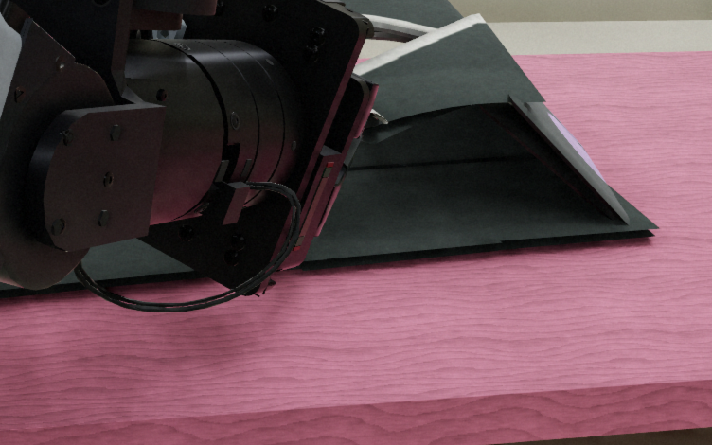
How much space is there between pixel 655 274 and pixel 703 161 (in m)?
0.136

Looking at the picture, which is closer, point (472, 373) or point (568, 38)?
point (472, 373)

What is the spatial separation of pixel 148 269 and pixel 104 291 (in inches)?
4.77

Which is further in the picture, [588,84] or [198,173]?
[588,84]

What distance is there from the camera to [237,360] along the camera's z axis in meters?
0.596

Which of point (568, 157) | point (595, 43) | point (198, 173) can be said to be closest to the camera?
point (198, 173)

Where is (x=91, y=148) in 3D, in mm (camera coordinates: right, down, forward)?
(-65, -18, 418)

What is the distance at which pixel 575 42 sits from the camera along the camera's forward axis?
132.4 cm

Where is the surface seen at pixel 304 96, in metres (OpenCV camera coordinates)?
(-0.017, -0.042, 0.561)

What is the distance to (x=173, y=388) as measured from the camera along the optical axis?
57.5 centimetres

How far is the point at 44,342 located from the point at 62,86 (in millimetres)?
206

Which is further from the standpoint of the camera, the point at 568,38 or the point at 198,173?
the point at 568,38

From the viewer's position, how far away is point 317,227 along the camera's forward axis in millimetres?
593

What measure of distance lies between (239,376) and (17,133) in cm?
20.5

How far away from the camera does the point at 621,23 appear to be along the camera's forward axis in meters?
1.378

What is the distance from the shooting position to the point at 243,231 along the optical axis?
57.5cm

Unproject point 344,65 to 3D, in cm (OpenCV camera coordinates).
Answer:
(-0.4, -5.1, 55.4)

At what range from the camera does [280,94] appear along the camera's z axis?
550mm

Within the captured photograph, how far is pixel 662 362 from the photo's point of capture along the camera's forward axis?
2.011ft

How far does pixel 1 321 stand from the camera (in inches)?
24.08

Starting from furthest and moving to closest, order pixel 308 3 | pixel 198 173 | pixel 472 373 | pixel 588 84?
pixel 588 84
pixel 472 373
pixel 308 3
pixel 198 173

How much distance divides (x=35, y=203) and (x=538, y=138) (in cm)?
34.8

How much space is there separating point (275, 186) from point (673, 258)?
225 mm
